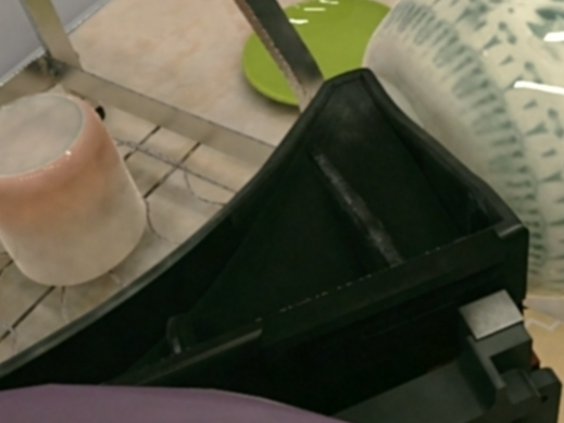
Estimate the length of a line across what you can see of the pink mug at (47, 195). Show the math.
Real span ≈ 10.1 cm
Endpoints: (11, 256), (97, 114)
Span in the image = √((97 − 11)² + (256 − 114)²) = 166 px
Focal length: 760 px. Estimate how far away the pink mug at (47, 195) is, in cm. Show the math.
Distance = focal length × real span / span in the image = 760 × 10.1 / 166 = 46.2 cm
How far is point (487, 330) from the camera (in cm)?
12.6
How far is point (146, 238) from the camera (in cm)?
56.0
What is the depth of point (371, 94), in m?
0.193
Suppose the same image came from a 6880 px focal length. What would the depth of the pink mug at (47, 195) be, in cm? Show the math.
Distance = focal length × real span / span in the image = 6880 × 10.1 / 166 = 418.6 cm
